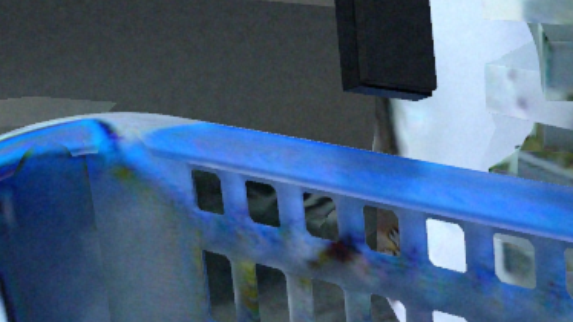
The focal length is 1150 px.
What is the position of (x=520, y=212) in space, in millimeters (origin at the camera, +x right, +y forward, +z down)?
(68, 332, 15)

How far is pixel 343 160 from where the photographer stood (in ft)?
1.22

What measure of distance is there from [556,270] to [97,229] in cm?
18.9

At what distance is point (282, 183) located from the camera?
390 millimetres

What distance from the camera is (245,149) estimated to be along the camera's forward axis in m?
0.40

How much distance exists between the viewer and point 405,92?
1.041 ft

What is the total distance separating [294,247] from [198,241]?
0.05 metres

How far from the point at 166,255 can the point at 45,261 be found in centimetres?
4.5

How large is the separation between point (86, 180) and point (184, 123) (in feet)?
0.15

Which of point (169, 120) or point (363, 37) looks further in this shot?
point (169, 120)

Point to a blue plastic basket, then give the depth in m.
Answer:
(91, 220), 0.442 m

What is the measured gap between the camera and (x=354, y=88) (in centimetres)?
30.8

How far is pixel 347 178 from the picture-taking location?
371 millimetres

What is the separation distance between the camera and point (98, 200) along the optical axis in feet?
1.44

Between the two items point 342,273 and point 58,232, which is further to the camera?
point 58,232

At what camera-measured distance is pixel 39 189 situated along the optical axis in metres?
0.43

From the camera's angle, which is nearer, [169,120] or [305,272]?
[305,272]

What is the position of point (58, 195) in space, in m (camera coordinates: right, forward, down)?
(-0.085, 0.433, 0.013)
